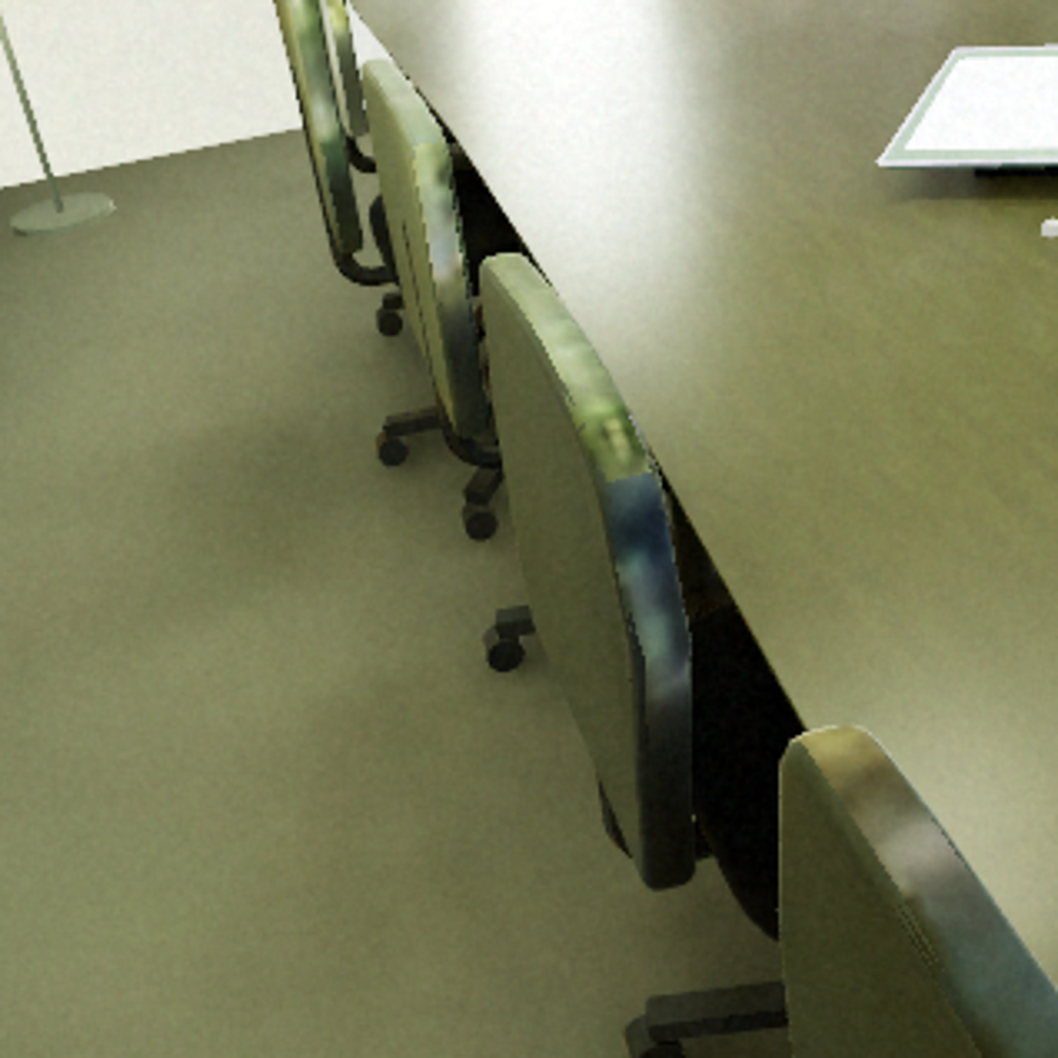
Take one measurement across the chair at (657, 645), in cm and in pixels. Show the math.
Actual size ≈ 53.9 cm
Endpoints: (521, 256), (755, 924)
Size in the image = sqrt((755 - 521)^2 + (924 - 256)^2) = 708 px
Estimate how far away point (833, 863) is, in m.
0.62
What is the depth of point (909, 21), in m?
2.09
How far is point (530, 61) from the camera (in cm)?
217.0
